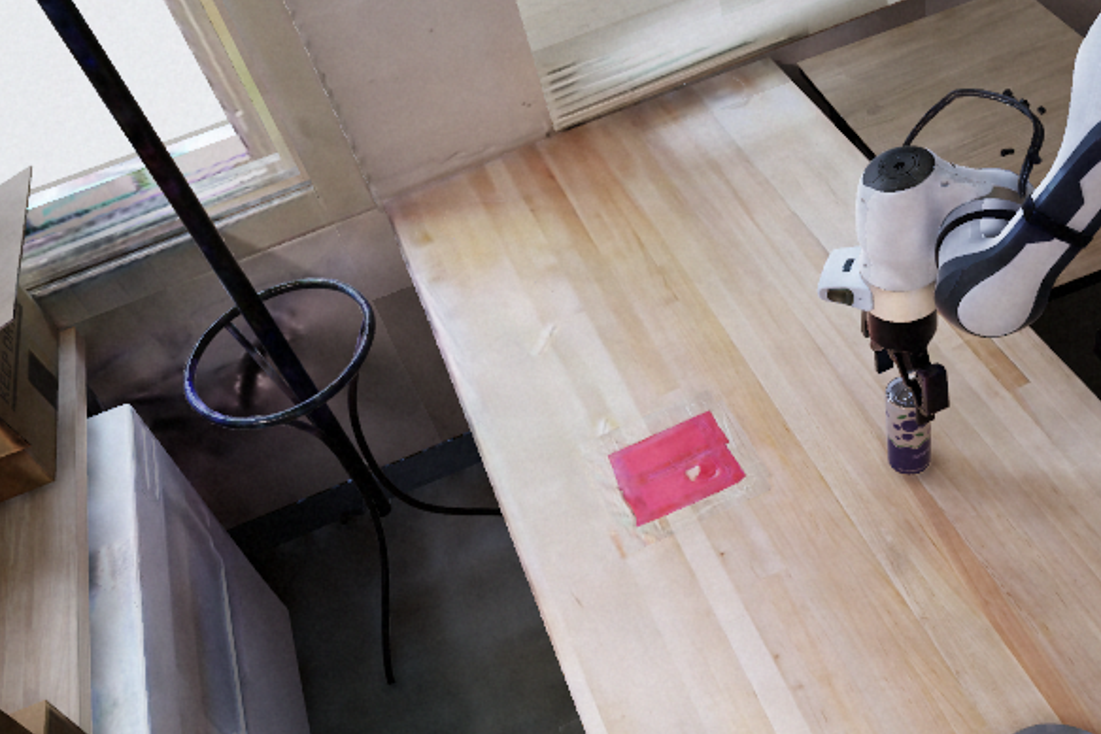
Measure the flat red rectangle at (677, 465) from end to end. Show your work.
Physical span: about 20.4 cm
Edges: (604, 499), (745, 435)
Span in pixels = sqrt((745 - 604)^2 + (499 - 435)^2) = 155 px
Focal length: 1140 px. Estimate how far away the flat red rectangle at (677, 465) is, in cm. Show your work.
Depth = focal length * physical span / span in pixels = 1140 * 20.4 / 155 = 150.0 cm
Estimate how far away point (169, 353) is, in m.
2.063
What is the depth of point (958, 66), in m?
2.011
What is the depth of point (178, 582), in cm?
176.8
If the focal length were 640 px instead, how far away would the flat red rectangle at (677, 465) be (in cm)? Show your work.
Depth = focal length * physical span / span in pixels = 640 * 20.4 / 155 = 84.2 cm
